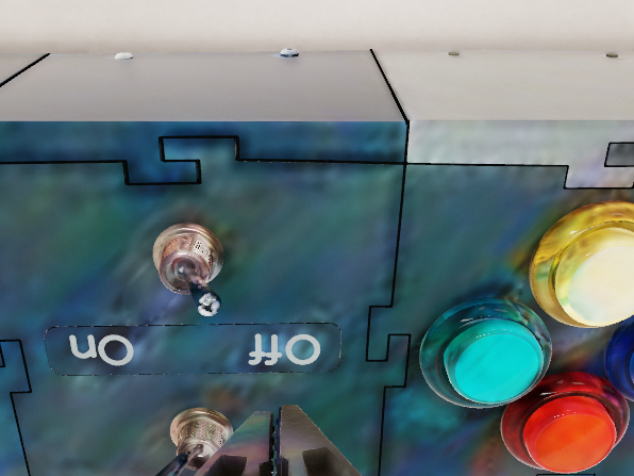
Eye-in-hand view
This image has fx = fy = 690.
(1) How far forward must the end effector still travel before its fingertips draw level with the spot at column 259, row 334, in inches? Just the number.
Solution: 1.4
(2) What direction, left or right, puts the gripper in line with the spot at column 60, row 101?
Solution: left
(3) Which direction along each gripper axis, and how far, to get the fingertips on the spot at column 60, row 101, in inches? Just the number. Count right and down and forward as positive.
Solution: (-2.0, -2.2, 2.0)
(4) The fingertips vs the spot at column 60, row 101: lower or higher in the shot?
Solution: lower
